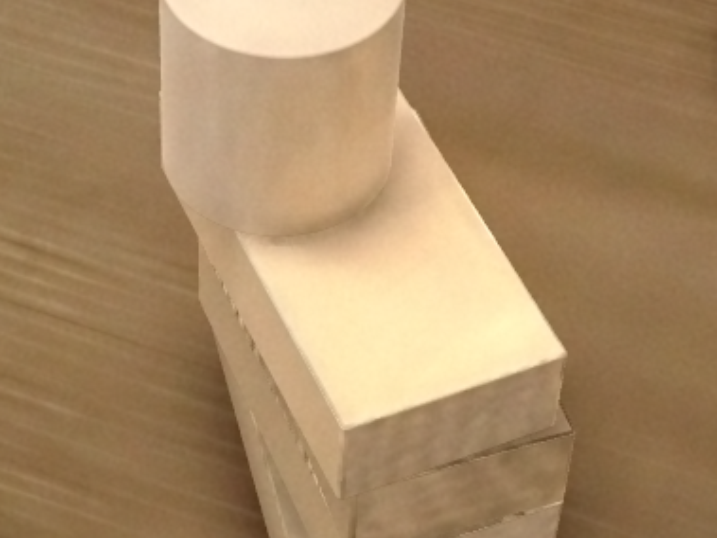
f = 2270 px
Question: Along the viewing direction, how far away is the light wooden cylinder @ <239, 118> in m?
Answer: 0.267 metres

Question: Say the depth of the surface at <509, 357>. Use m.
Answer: 0.271 metres

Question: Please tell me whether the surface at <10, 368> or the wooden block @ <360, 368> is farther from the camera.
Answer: The surface at <10, 368>

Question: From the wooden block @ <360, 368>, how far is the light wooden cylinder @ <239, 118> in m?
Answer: 0.033 metres

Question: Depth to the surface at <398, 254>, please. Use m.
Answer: 0.281 metres

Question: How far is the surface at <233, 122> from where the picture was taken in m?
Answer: 0.268 metres

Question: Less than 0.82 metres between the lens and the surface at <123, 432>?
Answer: Yep

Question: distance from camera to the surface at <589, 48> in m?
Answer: 0.393 metres

